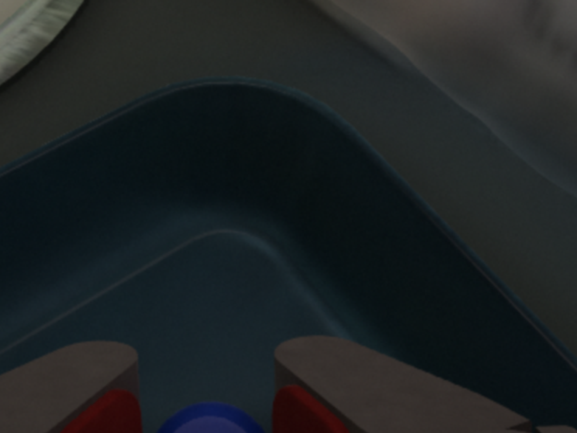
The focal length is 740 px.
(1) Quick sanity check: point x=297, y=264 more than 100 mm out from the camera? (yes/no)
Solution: Yes
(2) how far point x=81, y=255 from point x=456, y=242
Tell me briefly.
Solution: Around 112 mm.
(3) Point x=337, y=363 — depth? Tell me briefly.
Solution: About 149 mm.
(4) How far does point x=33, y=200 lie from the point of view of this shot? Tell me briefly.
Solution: I'd say 205 mm.
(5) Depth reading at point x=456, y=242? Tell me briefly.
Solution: 193 mm, roughly.
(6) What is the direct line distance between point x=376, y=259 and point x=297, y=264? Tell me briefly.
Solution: Just about 35 mm.
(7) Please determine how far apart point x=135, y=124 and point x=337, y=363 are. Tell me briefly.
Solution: Roughly 100 mm in a straight line.
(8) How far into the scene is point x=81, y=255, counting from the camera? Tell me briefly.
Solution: It's roughly 227 mm from the lens.
